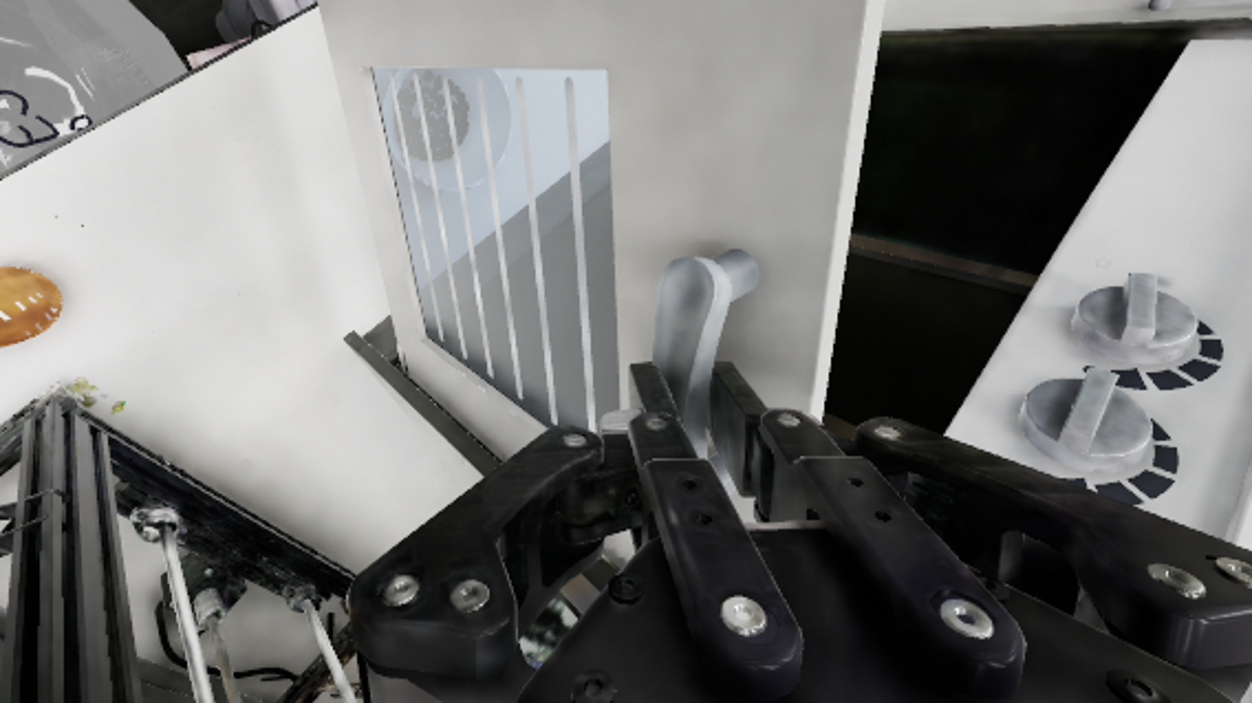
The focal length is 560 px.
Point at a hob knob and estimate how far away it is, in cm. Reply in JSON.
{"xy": [1147, 322], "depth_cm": 25.8}
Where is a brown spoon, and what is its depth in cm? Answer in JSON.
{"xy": [25, 311], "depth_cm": 35.9}
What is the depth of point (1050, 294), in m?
0.31
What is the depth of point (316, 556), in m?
0.52
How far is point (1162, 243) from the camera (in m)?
0.31
